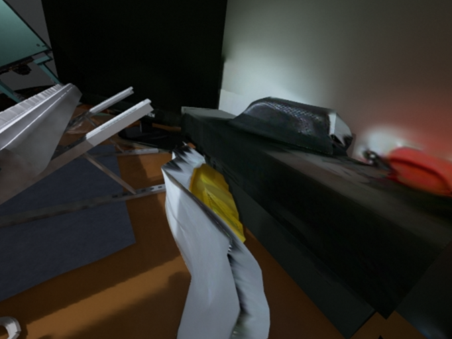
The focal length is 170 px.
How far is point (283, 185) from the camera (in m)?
0.143
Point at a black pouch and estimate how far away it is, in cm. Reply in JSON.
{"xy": [326, 136], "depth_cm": 17.2}
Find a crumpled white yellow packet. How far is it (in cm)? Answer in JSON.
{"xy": [222, 304], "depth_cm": 10.0}
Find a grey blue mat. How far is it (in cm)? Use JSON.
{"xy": [14, 249], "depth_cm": 16.7}
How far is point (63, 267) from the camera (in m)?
0.159
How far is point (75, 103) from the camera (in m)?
0.280
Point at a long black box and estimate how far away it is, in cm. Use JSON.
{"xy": [332, 214], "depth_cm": 11.2}
